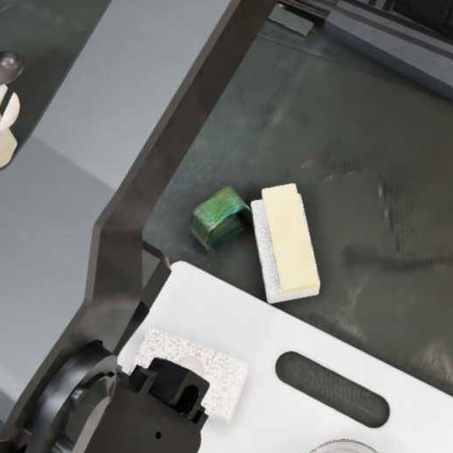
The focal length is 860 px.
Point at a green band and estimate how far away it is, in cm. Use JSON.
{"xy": [217, 216], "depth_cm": 58.8}
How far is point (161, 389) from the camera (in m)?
0.413
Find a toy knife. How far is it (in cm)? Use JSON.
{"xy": [8, 66], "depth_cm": 51.3}
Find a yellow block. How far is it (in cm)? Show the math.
Location: (283, 213)
Endpoints: (279, 186), (300, 291)
Size in the image = √((300 - 279)² + (291 - 186)²) = 107 px
Real size ≈ 7.7 cm
Depth = focal length × real size / size in the image = 860 × 7.7 / 107 = 61.9 cm
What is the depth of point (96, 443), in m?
0.394
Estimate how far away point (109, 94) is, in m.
0.268
